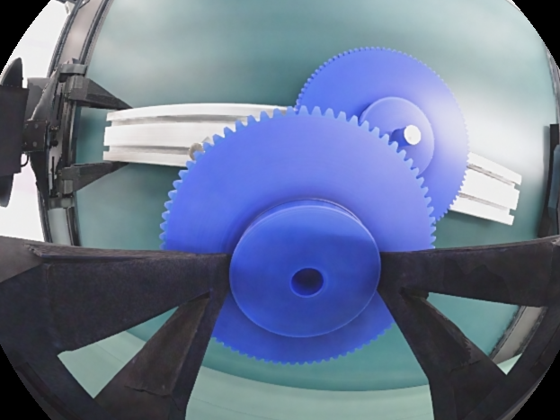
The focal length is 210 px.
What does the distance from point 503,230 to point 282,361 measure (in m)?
0.314

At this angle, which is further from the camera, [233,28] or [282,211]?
[233,28]

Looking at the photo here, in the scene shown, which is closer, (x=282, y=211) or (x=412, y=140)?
(x=282, y=211)

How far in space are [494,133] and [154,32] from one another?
45.4 centimetres

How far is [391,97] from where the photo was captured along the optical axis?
4.72 inches

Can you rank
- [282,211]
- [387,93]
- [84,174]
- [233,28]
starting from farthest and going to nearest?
[233,28] → [84,174] → [387,93] → [282,211]

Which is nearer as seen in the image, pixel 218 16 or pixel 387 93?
pixel 387 93

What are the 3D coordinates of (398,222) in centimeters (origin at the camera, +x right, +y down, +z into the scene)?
(4.8, 0.5, 7.7)

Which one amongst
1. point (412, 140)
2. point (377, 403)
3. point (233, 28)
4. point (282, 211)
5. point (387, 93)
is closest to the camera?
point (282, 211)

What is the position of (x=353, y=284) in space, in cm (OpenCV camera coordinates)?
(2.7, 2.7, 7.2)

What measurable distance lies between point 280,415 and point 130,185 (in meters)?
0.376

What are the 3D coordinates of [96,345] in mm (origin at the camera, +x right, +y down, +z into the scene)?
(-334, 247, 232)

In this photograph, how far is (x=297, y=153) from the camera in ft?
0.237

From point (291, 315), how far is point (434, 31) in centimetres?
31.1

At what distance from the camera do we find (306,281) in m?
0.084

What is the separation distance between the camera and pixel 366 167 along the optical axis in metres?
0.073

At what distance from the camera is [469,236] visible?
0.185 m

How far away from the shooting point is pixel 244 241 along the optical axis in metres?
0.069

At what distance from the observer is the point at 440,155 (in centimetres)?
13.1

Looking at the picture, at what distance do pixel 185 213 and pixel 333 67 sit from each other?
14.0cm

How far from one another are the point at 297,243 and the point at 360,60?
145 mm

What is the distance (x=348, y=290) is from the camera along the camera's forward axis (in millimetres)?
73

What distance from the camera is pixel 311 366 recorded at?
255 mm
